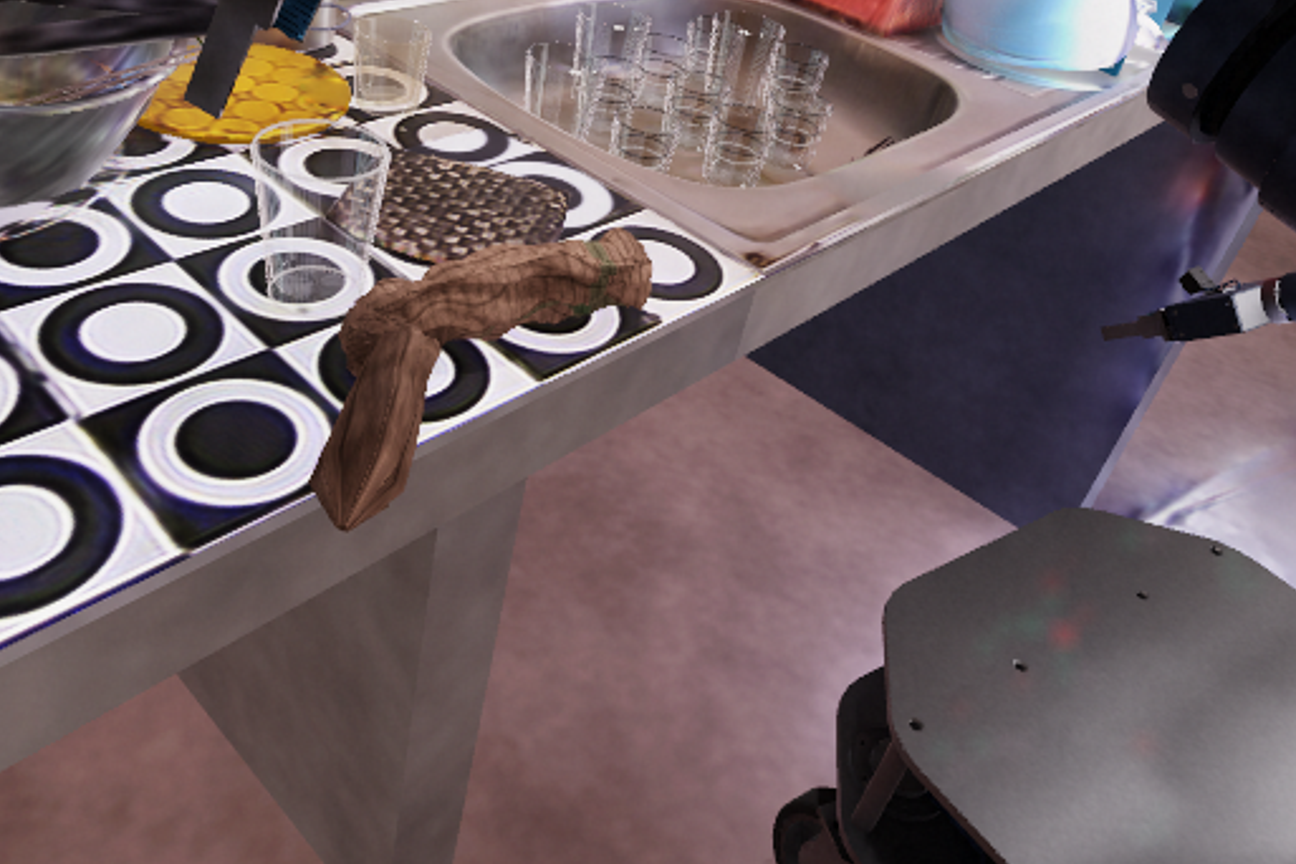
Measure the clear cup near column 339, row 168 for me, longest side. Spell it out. Eleven centimetres
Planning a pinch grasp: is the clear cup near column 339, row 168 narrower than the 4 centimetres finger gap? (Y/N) N
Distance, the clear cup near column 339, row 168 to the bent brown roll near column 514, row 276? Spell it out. Twelve centimetres
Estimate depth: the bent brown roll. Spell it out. Fifty-six centimetres
